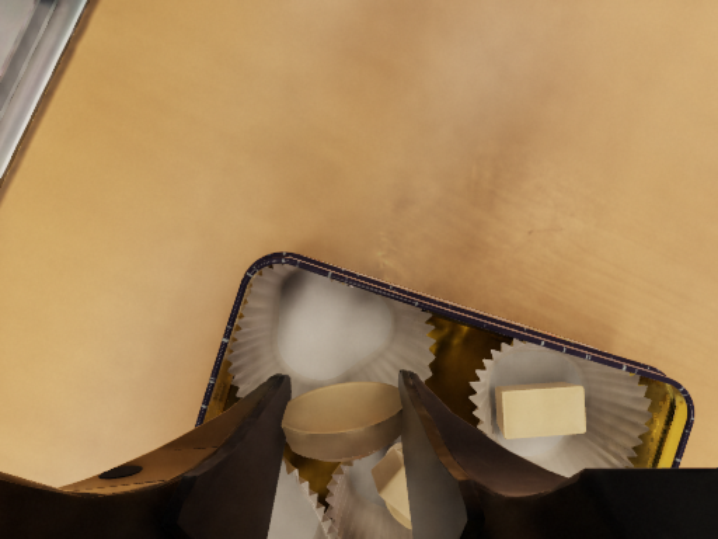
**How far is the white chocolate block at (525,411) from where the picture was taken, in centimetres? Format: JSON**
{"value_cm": 19.1}

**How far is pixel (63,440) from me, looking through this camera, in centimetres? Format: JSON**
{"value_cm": 19.8}

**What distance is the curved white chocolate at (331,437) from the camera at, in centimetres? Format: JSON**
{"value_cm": 12.6}

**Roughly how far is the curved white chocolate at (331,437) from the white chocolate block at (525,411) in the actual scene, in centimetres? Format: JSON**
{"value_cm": 10.5}

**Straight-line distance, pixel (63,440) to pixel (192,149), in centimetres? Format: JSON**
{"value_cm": 14.3}

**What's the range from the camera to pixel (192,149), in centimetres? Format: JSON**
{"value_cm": 19.6}

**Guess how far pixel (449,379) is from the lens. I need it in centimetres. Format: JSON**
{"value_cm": 20.4}

